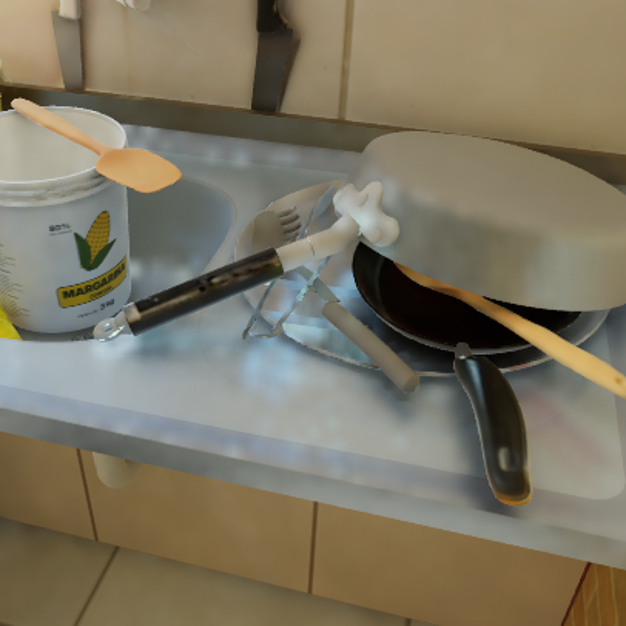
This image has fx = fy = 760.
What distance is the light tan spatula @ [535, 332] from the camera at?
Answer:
59.8 centimetres
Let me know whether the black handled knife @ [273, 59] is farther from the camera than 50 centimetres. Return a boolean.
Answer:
true
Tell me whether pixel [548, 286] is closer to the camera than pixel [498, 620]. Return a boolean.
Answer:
true
